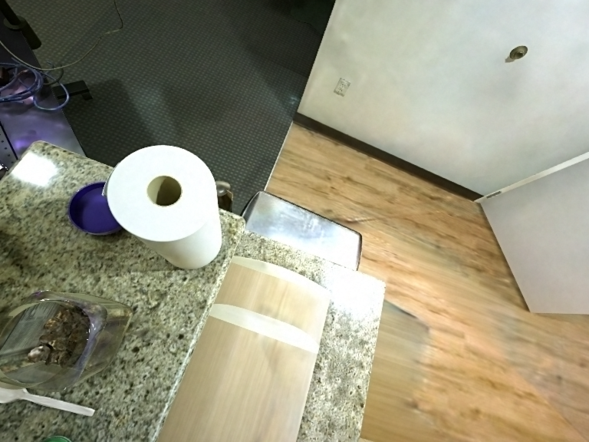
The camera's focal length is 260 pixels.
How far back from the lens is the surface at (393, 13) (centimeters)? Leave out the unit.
116
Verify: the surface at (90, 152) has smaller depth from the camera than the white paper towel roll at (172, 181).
No.
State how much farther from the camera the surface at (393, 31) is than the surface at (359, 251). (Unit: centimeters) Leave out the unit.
19
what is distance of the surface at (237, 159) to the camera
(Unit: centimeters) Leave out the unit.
175
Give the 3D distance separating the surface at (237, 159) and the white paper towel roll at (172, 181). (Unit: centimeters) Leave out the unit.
146
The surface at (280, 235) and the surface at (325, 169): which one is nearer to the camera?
surface at (280, 235)
